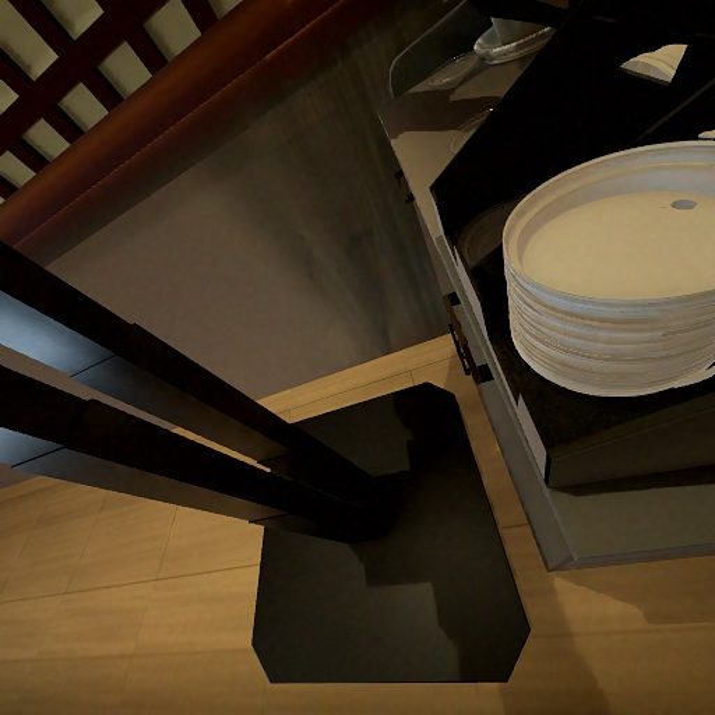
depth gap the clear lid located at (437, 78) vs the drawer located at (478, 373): 27.6 cm
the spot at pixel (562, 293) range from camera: 11.4 cm
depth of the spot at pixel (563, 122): 23.6 cm
